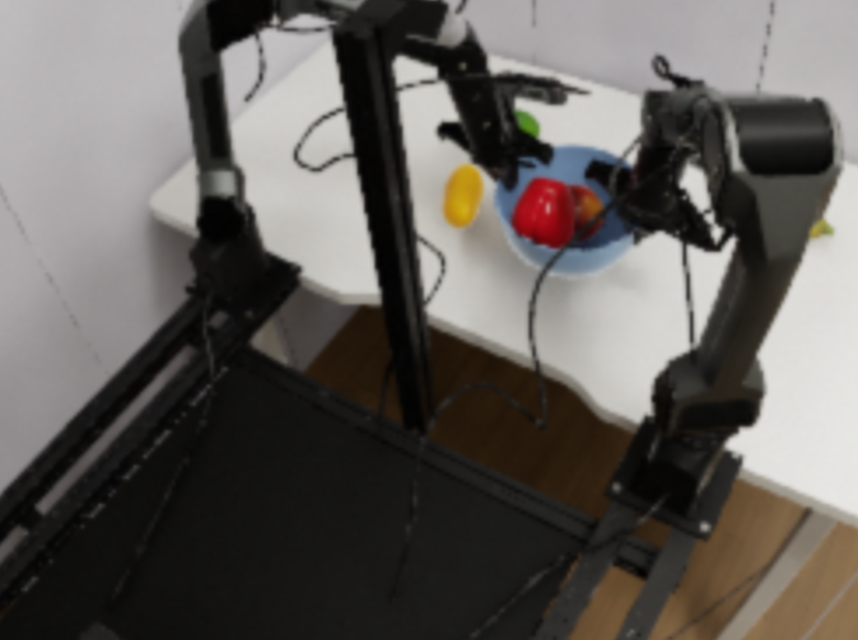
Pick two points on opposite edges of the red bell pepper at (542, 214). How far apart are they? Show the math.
Physical size ~ 8.1 cm
Edges: (542, 178), (542, 244)
Size in pixels = 244 - 178 = 66 px
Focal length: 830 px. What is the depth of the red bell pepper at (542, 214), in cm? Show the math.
Distance from the camera = focal length * physical size / size in pixels = 830 * 8.1 / 66 = 101.9 cm
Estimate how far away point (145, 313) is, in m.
1.448
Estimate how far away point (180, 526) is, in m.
0.901
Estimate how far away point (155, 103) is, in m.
1.298
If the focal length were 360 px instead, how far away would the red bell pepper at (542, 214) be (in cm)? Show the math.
Distance from the camera = focal length * physical size / size in pixels = 360 * 8.1 / 66 = 44.2 cm
